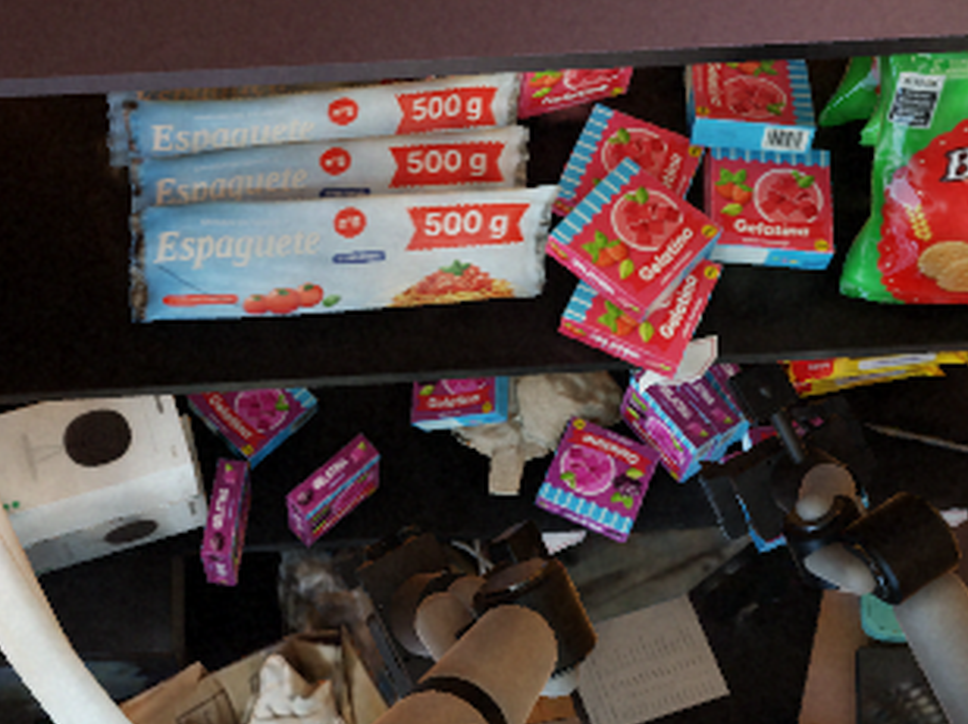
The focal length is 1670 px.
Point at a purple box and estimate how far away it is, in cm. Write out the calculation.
Position in the image: (346, 468)
Endpoints: (291, 526), (378, 452)
Size in the image = √((378 - 291)² + (526 - 452)²) = 114 px
Physical size ≈ 10.7 cm
Depth = focal length · physical size / size in the image = 1670 · 10.7 / 114 = 156.7 cm
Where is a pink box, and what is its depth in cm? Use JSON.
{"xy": [612, 330], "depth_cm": 118.6}
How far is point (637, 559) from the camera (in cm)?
179.1
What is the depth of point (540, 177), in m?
1.274
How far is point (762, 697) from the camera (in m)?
1.848
